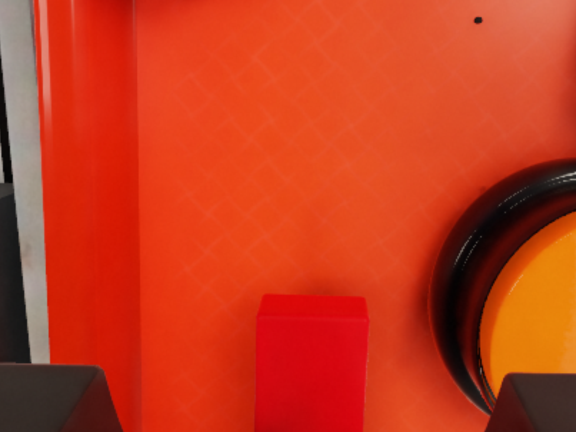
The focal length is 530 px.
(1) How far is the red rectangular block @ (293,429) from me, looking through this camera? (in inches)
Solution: 5.6 inches
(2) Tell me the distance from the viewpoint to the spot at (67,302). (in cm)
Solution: 15.2 centimeters
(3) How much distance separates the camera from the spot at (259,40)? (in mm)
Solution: 144 millimeters
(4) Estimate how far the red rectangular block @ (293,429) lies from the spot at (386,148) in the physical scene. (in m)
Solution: 0.080 meters
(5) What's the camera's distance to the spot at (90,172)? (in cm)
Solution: 14.5 centimeters
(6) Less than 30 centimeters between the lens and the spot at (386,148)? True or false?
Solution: true
